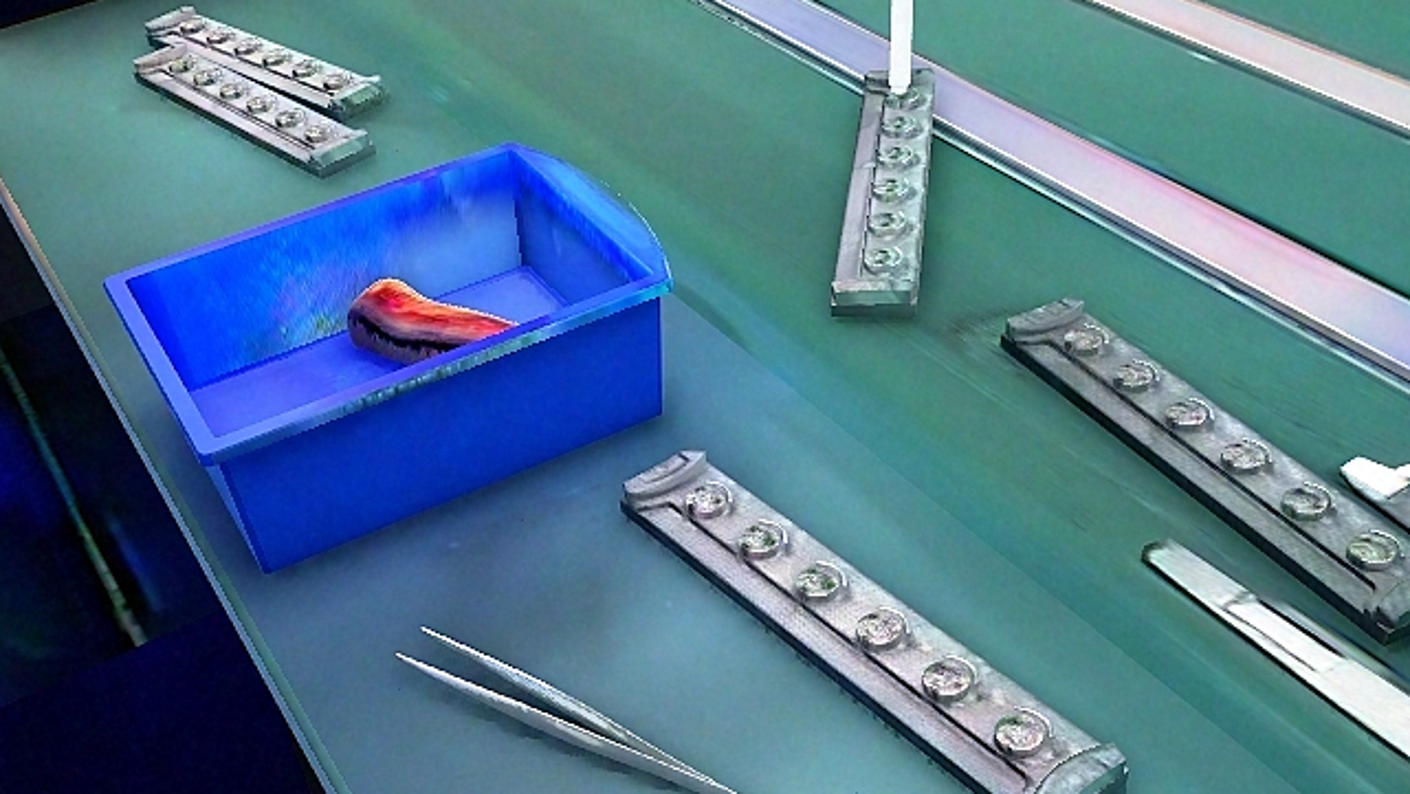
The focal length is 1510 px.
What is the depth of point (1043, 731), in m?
0.49
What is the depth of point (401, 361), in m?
0.69
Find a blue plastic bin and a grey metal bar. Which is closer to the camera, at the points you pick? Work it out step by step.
Blue plastic bin: pixel (311, 476), depth ≈ 58.4 cm
Grey metal bar: pixel (883, 190), depth ≈ 74.7 cm
Depths: 58.4 < 74.7
Answer: blue plastic bin
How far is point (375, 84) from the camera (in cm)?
90.9
